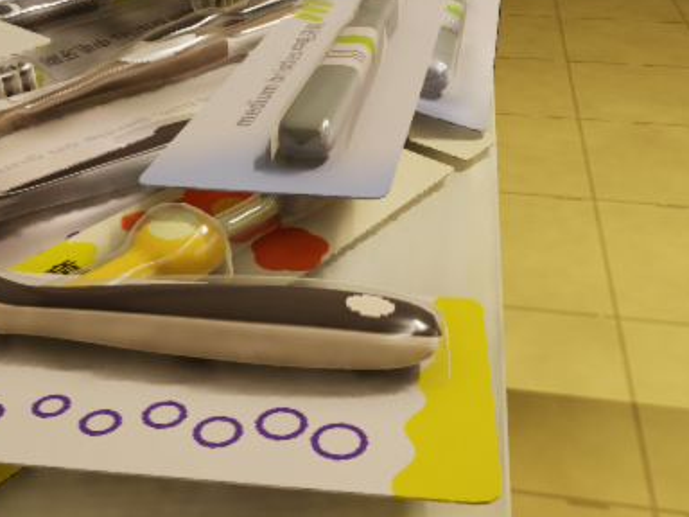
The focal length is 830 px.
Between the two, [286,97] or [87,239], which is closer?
[87,239]

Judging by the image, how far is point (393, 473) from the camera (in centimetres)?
11.6

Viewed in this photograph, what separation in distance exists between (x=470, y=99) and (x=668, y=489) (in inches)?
63.75

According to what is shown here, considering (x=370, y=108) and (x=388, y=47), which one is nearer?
(x=370, y=108)

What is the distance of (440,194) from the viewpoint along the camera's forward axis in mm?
220

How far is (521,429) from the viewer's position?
1.800 metres

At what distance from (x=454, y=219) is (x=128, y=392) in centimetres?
10.4

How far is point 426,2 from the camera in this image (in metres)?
0.295

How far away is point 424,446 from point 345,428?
12 mm

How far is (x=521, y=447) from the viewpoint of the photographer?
1.758m

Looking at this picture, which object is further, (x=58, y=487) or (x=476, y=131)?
(x=476, y=131)

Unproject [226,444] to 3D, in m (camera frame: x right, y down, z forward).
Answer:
(-0.017, 0.027, 0.121)

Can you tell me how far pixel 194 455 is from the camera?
119mm

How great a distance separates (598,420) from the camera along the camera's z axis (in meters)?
1.825

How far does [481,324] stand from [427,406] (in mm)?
28

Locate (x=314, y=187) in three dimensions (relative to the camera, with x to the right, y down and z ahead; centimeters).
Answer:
(-0.6, -1.5, 17.4)

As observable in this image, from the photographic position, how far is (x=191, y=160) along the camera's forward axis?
0.187 m
